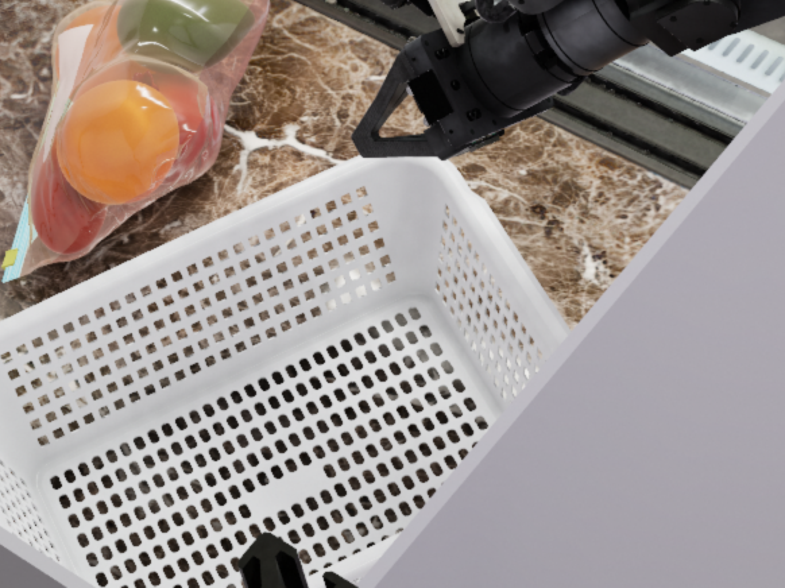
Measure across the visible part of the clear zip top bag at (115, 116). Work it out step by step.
Physical size ≈ 11.6 cm
Endpoints: (50, 102), (221, 140)
Size in pixels = √((221 − 50)² + (140 − 102)²) = 175 px
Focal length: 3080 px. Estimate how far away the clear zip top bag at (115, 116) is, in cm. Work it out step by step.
Depth = focal length × physical size ÷ size in pixels = 3080 × 11.6 ÷ 175 = 204.2 cm
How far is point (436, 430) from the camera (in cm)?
186.9
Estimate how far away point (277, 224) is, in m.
1.886
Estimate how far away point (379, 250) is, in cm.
191.8
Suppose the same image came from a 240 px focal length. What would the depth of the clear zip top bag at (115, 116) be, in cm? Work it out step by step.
Depth = focal length × physical size ÷ size in pixels = 240 × 11.6 ÷ 175 = 15.9 cm
